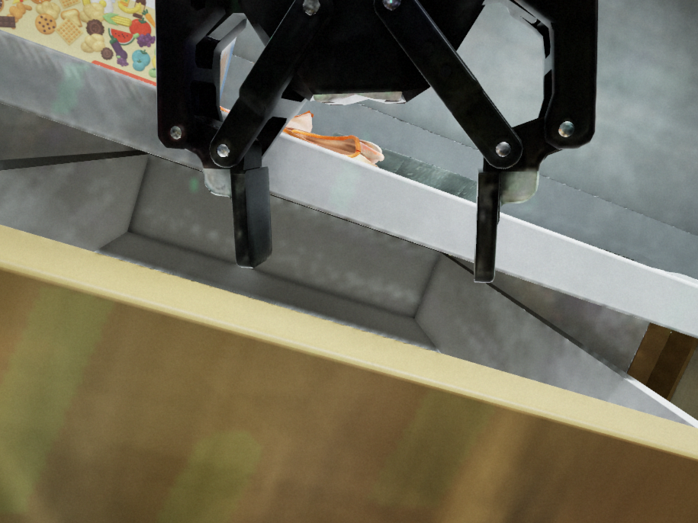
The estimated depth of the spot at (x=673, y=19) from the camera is 90.1 centimeters.
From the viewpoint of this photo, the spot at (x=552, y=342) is 37.7 centimeters away.
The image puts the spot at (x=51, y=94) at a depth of 21.6 centimeters.
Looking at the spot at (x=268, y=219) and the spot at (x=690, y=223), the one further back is the spot at (x=690, y=223).
